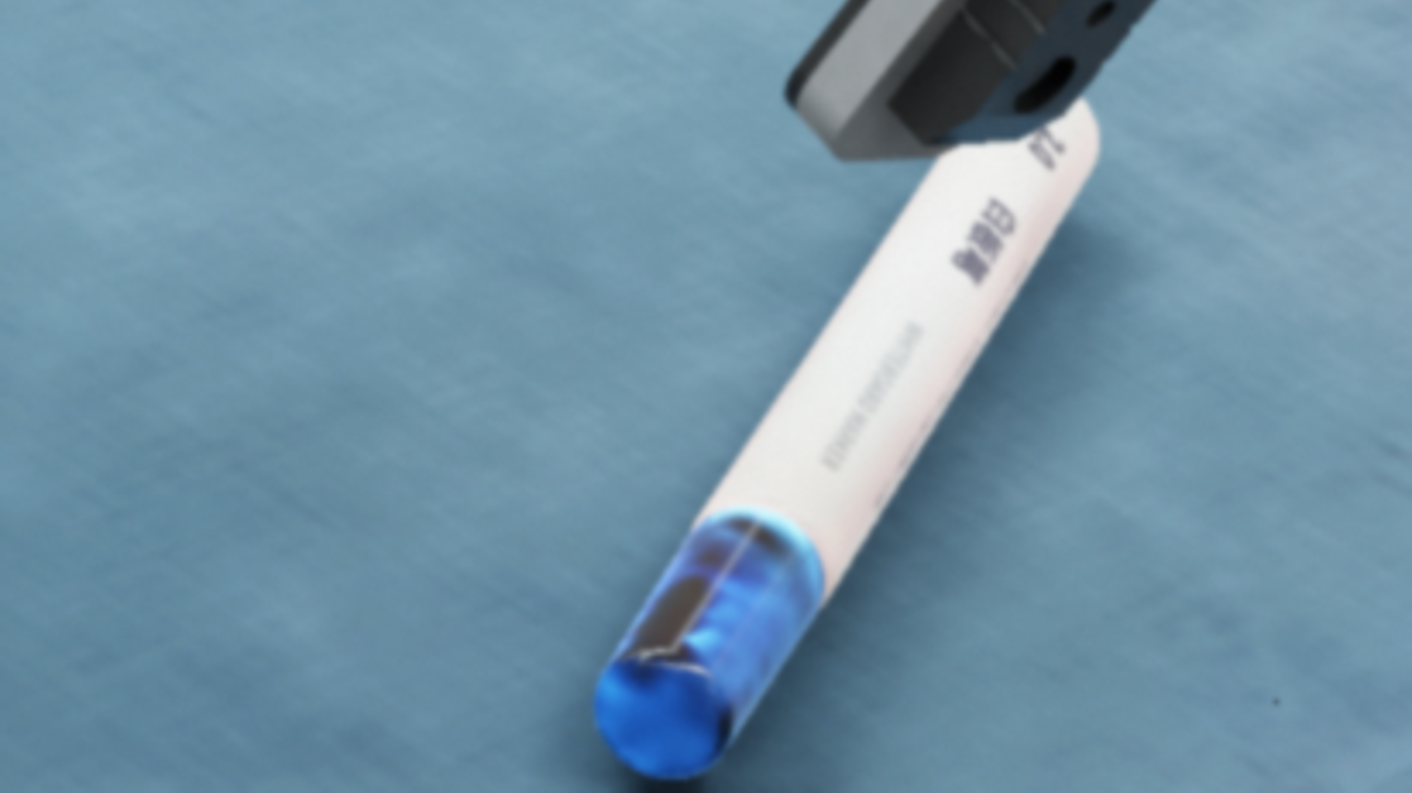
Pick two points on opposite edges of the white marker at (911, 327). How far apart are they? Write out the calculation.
True size ~ 1.5 cm
Endpoints: (852, 288), (970, 367)
Size in pixels = sqrt((970 - 852)**2 + (367 - 288)**2) = 142 px
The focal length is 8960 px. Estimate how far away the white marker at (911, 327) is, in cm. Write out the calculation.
Distance from the camera = focal length * true size / size in pixels = 8960 * 1.5 / 142 = 94.6 cm
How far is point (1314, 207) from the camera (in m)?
1.01
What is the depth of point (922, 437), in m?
0.92
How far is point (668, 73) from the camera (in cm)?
99.5
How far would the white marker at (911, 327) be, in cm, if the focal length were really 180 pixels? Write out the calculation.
Distance from the camera = focal length * true size / size in pixels = 180 * 1.5 / 142 = 1.9 cm
